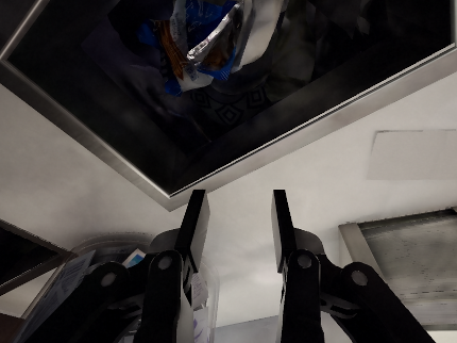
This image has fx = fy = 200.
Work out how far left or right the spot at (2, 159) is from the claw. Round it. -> It comes to 9 inches left.
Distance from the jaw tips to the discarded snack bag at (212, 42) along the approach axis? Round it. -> 9 inches more.
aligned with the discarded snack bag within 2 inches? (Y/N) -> N
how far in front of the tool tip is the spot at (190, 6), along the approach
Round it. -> 9 inches along the approach axis.
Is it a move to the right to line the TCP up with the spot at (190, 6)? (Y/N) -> N
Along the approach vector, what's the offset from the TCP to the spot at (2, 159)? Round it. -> Something like 3 inches.
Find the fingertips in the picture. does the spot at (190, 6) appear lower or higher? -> In the picture, the spot at (190, 6) appears higher than the fingertips.
